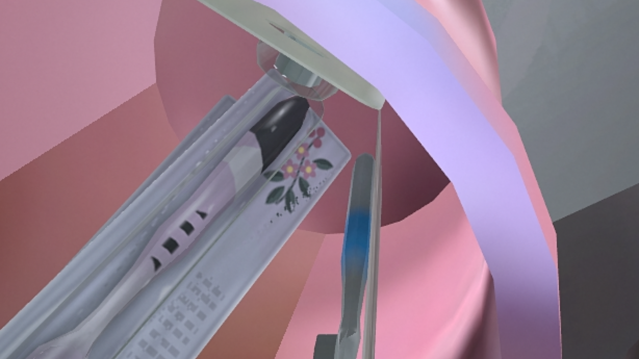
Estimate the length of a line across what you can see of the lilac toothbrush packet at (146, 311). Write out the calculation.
True size ≈ 5.6 cm
Opposite edges: (76, 257), (200, 352)
Apparent size = √((200 - 76)² + (352 - 257)²) = 156 px
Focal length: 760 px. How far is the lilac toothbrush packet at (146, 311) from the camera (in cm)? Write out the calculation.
Distance from the camera = focal length · true size / apparent size = 760 · 5.6 / 156 = 27.3 cm
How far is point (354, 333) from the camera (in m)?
0.207
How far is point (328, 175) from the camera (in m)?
0.354
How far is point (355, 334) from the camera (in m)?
0.207
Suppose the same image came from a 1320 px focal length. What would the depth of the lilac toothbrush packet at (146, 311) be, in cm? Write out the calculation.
Distance from the camera = focal length · true size / apparent size = 1320 · 5.6 / 156 = 47.4 cm
